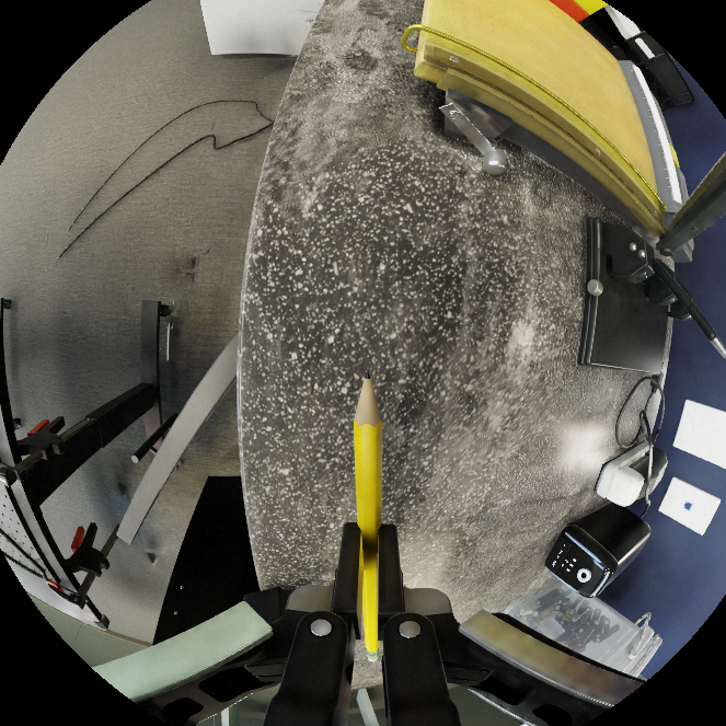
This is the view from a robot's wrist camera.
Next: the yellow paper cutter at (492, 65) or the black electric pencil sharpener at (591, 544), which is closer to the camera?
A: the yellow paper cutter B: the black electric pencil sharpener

A

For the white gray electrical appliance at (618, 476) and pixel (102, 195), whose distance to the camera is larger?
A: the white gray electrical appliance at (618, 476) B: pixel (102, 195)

B

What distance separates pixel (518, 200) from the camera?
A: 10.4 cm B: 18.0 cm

B

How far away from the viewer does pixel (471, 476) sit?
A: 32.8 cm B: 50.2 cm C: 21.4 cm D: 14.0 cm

C

